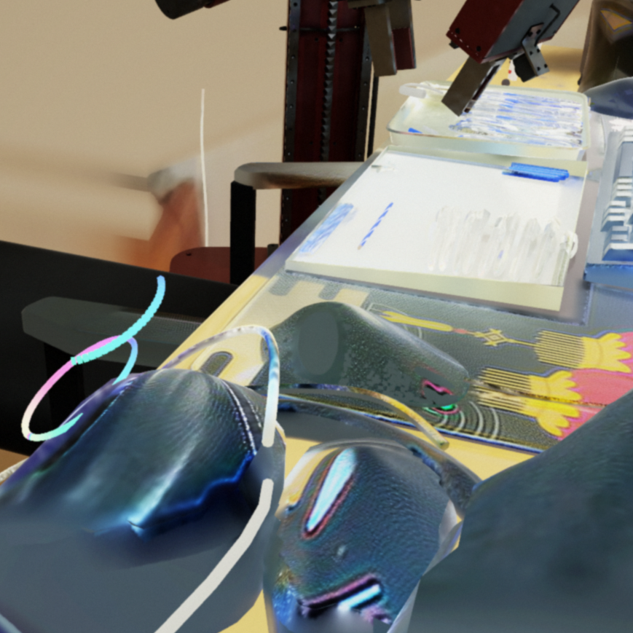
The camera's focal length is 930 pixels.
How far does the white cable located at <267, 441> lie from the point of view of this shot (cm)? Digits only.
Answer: 34.1
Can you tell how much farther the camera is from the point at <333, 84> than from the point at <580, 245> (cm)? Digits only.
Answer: 77.4
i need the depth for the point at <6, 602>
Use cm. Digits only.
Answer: 36.7
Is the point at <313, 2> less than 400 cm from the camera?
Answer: Yep
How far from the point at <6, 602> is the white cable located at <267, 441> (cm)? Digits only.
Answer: 12.8
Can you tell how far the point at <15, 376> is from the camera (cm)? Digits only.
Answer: 109.7
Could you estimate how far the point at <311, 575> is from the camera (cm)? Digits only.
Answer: 36.2
